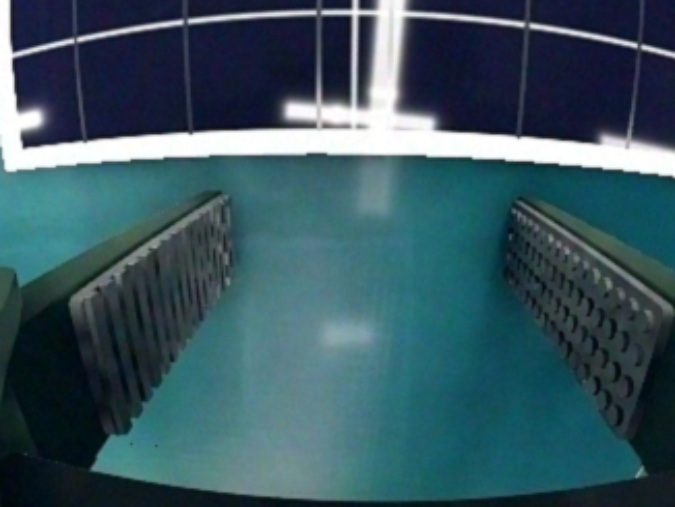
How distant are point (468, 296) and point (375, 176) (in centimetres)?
4.3

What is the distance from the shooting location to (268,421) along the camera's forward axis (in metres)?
0.148

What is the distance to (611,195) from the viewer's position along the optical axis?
0.109 m

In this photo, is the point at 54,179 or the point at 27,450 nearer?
the point at 27,450

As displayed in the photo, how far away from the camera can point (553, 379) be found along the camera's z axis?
13.6 centimetres

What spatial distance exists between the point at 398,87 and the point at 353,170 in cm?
2.3

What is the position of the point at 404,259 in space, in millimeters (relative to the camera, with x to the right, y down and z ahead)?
(18, 2, 120)

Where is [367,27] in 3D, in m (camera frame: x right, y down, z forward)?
(0.006, -0.050, 0.094)

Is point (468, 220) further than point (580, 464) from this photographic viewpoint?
No

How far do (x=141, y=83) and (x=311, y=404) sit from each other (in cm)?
10.8

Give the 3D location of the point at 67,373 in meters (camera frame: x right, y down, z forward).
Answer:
(-0.034, 0.015, 0.049)

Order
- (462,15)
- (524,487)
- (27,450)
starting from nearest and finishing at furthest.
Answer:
(27,450), (462,15), (524,487)

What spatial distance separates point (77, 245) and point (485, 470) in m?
0.163

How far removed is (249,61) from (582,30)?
0.259 ft

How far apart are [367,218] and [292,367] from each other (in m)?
0.053

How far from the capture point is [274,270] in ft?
0.406

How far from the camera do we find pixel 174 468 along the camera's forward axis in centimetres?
16.4

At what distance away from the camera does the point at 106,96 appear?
0.102 metres

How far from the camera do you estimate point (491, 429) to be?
0.146 meters

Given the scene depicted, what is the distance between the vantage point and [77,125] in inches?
4.15

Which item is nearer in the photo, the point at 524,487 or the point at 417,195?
the point at 417,195

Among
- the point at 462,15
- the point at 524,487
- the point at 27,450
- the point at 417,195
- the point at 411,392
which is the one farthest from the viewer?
the point at 524,487

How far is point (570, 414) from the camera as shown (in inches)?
5.61
